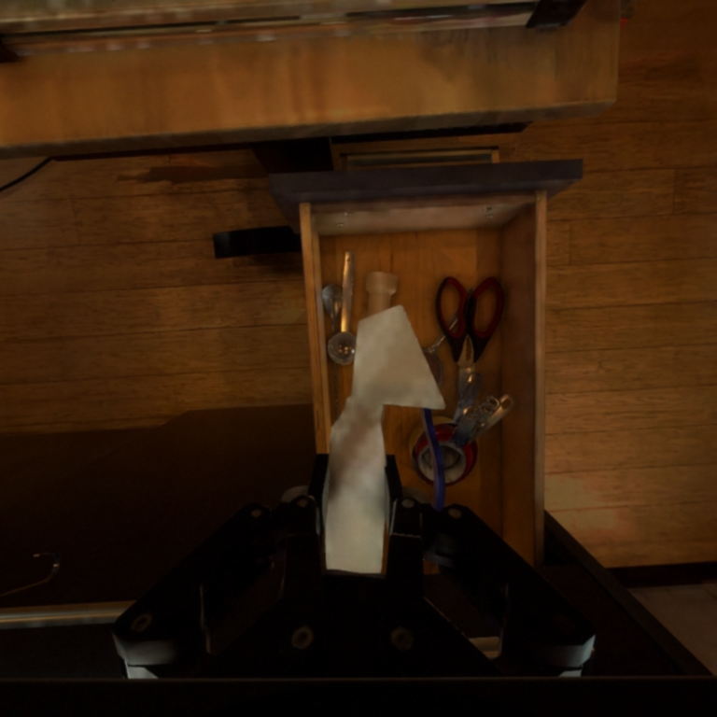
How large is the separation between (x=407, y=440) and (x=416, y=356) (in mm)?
327

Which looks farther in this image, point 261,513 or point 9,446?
point 9,446

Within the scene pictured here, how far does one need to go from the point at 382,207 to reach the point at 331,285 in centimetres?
11.9

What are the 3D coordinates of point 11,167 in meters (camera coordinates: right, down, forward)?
(-1.024, -0.564, 0.987)

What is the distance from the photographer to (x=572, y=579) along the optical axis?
35.5 cm

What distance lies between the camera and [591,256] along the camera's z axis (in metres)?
1.05

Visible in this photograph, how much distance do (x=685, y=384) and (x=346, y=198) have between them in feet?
4.42

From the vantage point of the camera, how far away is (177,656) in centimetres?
9.1

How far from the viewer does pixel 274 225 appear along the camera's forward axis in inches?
40.17

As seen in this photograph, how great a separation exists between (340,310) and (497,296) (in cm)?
21.3

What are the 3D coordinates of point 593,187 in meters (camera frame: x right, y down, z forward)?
(0.720, -0.525, 1.025)

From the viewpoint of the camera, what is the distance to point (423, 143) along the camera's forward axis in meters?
1.00

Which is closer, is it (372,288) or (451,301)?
(372,288)

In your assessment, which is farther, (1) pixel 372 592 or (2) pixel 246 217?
(2) pixel 246 217

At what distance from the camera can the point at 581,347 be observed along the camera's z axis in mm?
1082

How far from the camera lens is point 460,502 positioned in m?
0.49

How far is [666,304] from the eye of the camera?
1071 millimetres

